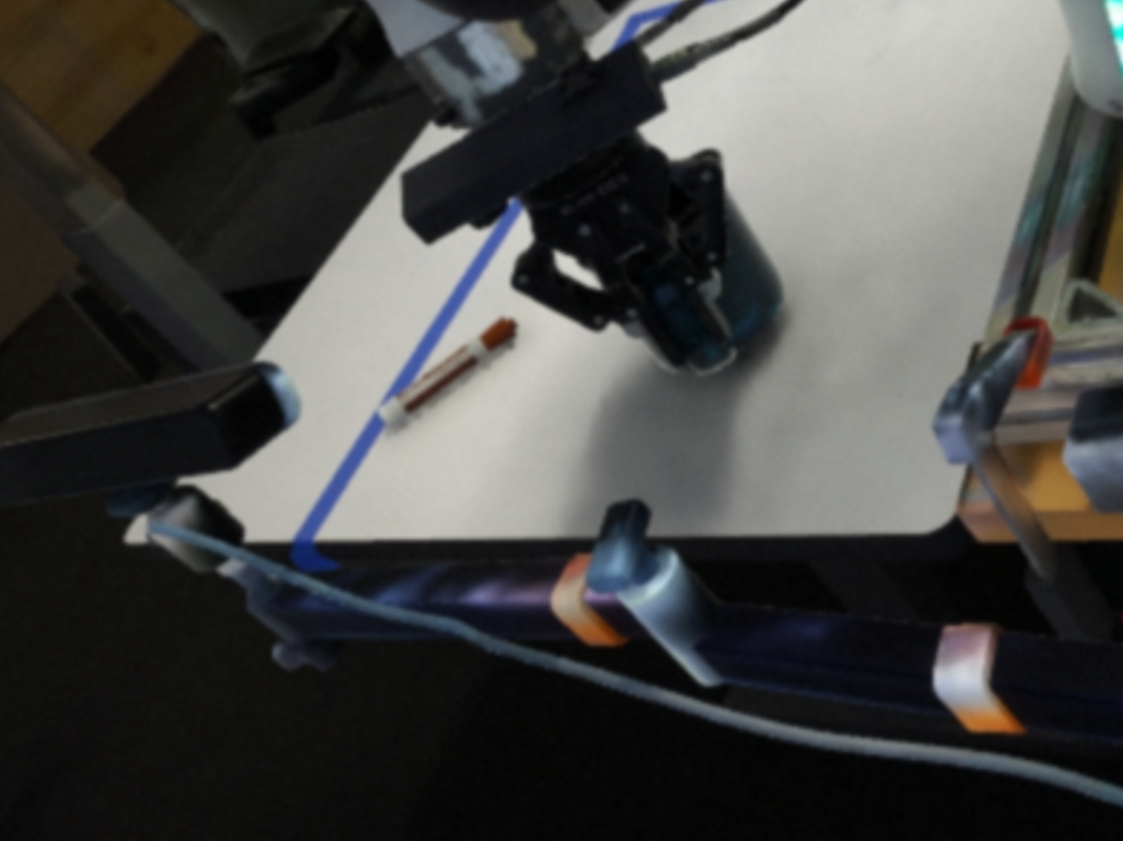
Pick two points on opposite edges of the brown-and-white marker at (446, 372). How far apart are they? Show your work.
Real span ≈ 9.3 cm
Opposite edges: (382, 420), (484, 345)
Span in the image = √((484 - 382)² + (420 - 345)²) = 127 px
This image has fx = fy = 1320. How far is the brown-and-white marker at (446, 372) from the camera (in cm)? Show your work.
Depth = focal length · real span / span in the image = 1320 · 9.3 / 127 = 96.7 cm
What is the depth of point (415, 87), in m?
2.241
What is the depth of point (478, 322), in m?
1.032
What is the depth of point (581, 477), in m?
0.820
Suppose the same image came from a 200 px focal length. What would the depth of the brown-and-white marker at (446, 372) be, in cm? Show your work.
Depth = focal length · real span / span in the image = 200 · 9.3 / 127 = 14.6 cm
